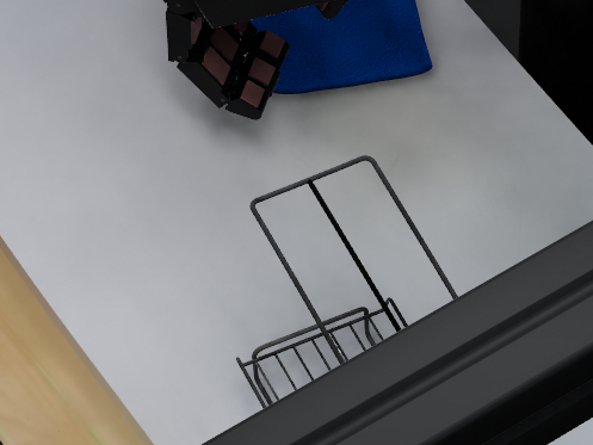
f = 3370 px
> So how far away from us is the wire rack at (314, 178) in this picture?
8.8 ft
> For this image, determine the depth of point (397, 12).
10.2 ft
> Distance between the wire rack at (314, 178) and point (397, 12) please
1.5 ft
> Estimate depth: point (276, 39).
10.0 ft
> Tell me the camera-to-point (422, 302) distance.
9.6 ft
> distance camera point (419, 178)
9.9 ft
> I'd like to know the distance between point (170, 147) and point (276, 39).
0.4 ft
